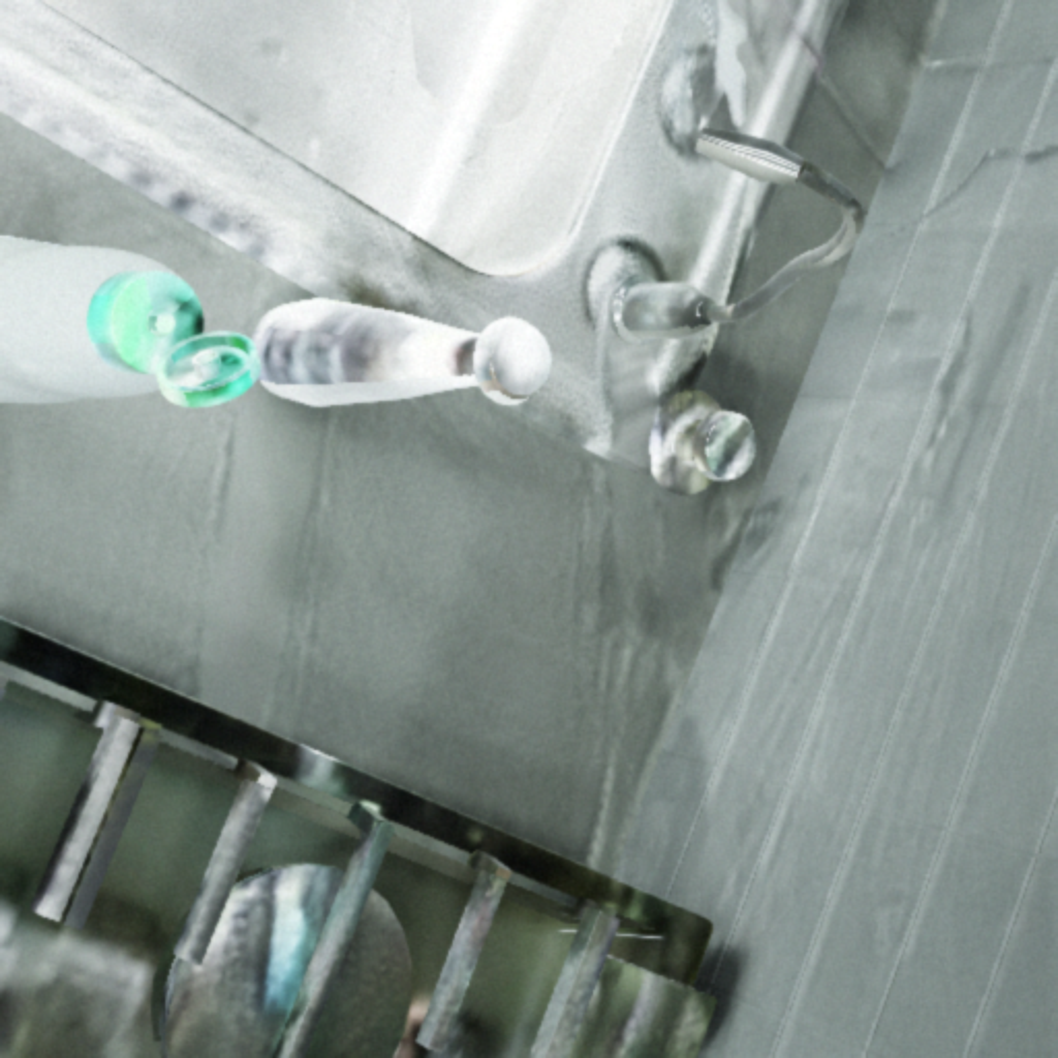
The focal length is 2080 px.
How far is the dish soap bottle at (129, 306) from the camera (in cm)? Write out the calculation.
Physical span ≈ 4.4 cm
Endpoints: (128, 396), (131, 252)
Span in the image = √((131 - 128)² + (396 - 252)²) = 144 px
Distance = focal length · physical span / span in the image = 2080 · 4.4 / 144 = 63.6 cm
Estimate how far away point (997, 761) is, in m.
0.868
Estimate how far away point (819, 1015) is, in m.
0.884
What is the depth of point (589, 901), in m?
0.894
